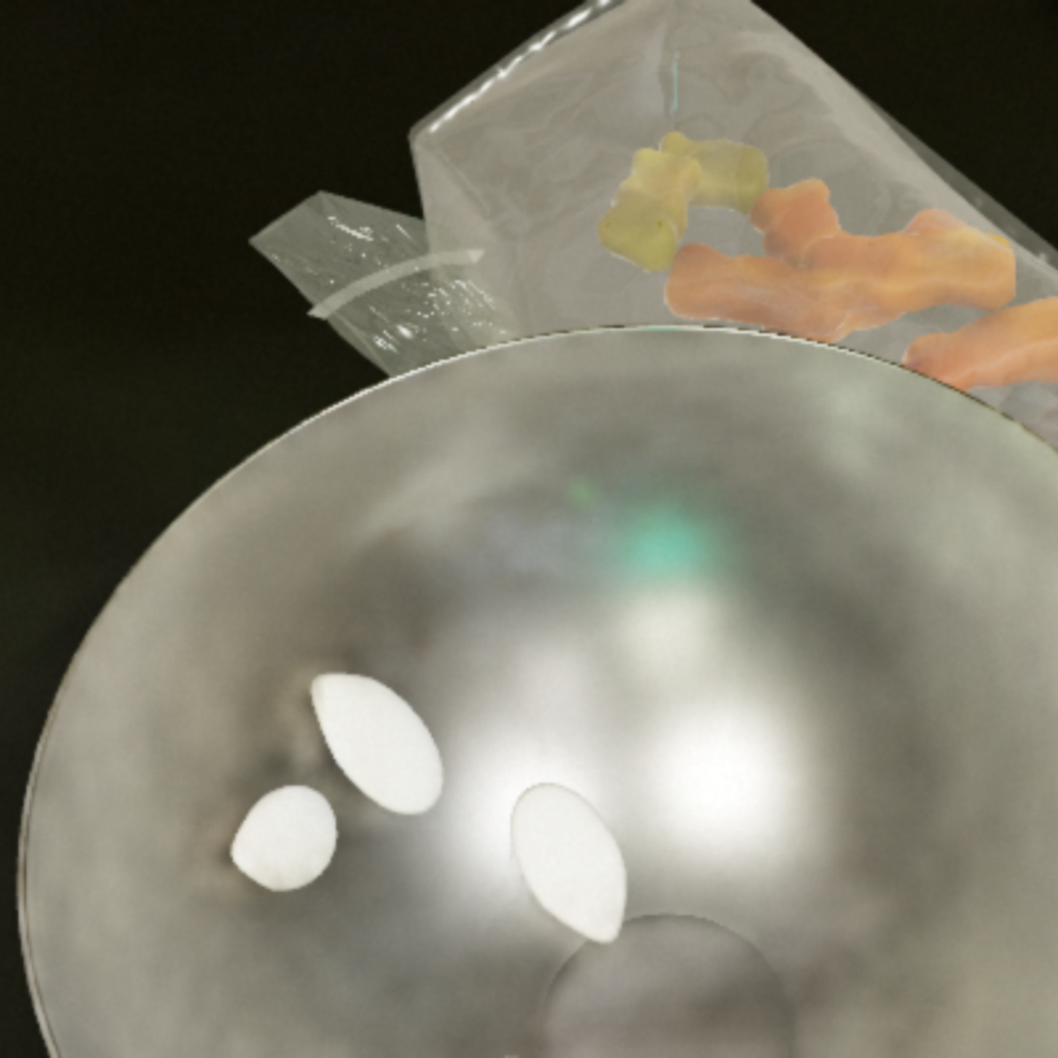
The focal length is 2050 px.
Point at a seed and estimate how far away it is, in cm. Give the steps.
Pixel: (580, 876)
Edges: (527, 788), (616, 935)
Apparent span = √((616 - 527)² + (935 - 788)²) = 172 px
Actual span ≈ 2.1 cm
Depth = focal length · actual span / apparent span = 2050 · 2.1 / 172 = 25.0 cm
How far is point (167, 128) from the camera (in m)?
0.355
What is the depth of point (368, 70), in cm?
36.5
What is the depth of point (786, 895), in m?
0.256
